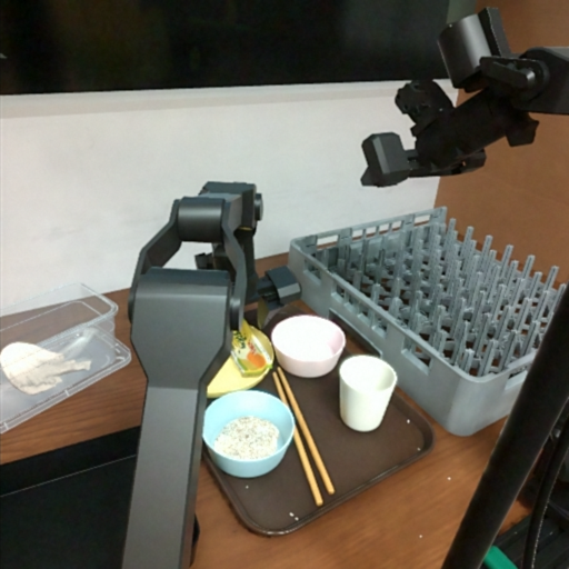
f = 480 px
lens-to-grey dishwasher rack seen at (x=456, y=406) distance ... 661 mm
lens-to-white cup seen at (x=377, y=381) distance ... 689 mm
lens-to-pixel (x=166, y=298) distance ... 341 mm
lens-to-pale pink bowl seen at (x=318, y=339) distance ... 835 mm
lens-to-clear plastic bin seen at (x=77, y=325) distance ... 819 mm
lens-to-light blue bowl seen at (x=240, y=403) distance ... 665 mm
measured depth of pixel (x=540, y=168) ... 1065 mm
